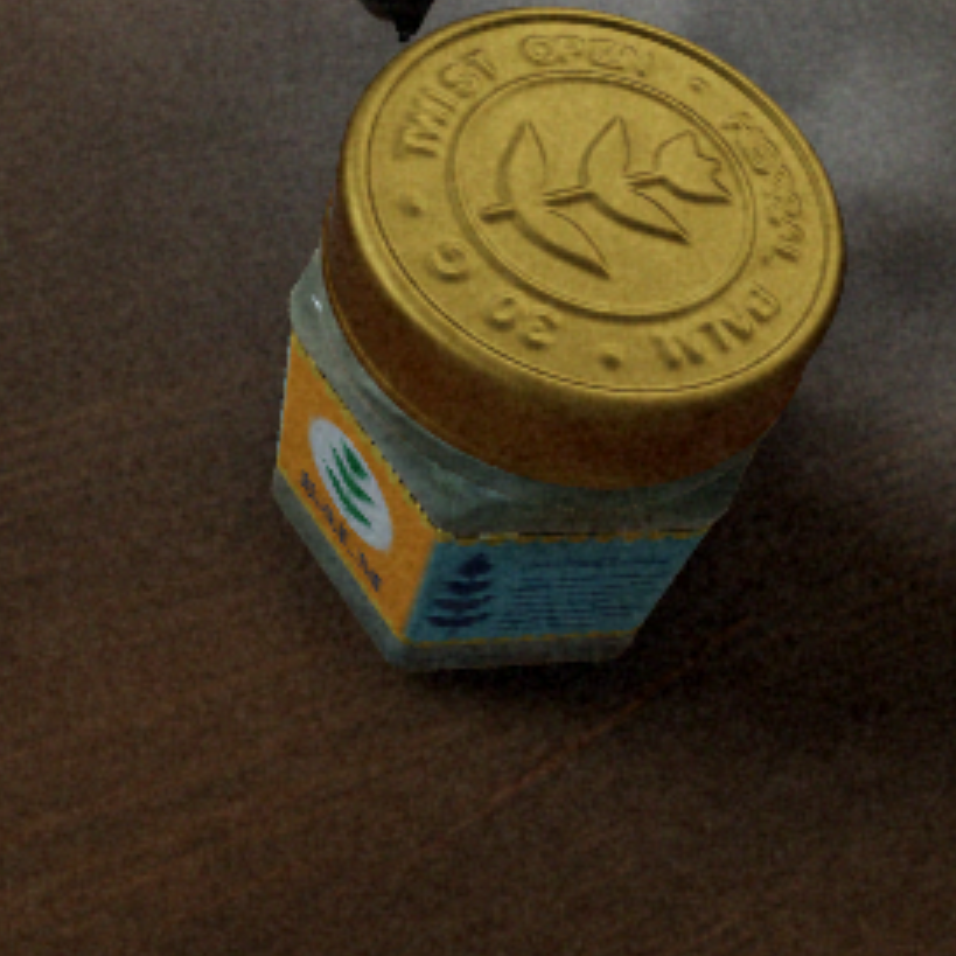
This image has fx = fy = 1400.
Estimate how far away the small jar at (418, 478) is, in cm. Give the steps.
Real span ~ 3.7 cm
Endpoints: (280, 422), (671, 582)
Span in pixels = sqrt((671 - 280)**2 + (582 - 422)**2) = 422 px
Depth = focal length * real span / span in pixels = 1400 * 3.7 / 422 = 12.3 cm
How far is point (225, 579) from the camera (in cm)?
13.3
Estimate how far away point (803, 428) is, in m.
0.162
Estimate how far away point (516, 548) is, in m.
0.111
